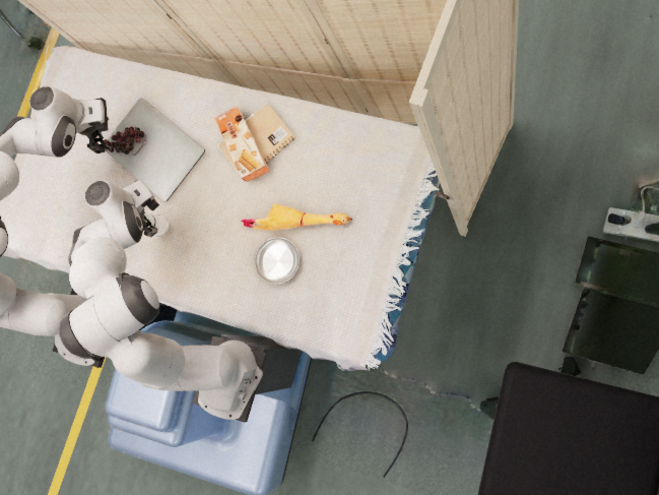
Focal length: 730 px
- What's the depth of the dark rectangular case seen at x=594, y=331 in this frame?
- 253 centimeters
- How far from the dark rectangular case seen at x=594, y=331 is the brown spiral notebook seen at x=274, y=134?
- 129 centimeters
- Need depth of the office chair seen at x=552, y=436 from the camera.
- 218 centimeters
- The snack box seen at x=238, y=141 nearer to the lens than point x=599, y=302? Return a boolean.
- true
